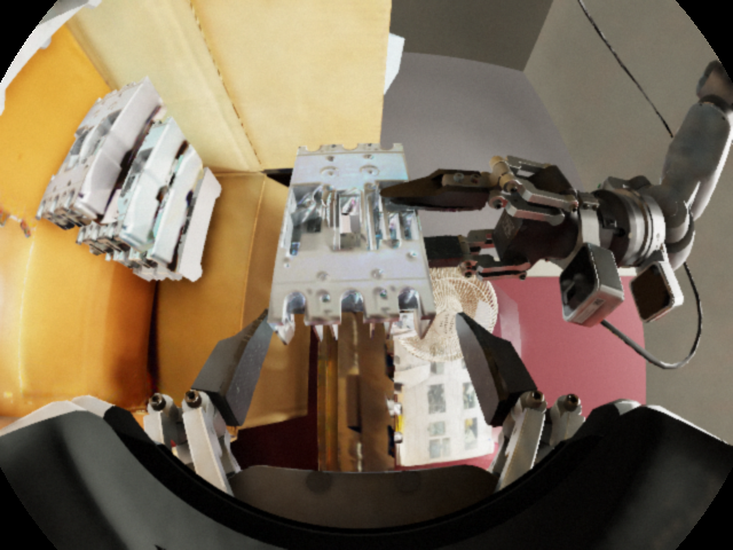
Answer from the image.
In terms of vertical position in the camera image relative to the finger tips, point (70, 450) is further down.
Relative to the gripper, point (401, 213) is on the right.
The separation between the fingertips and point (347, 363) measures 8.0 inches.
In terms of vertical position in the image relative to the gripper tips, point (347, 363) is further down.
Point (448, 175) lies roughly 3.4 inches from the fingertips.
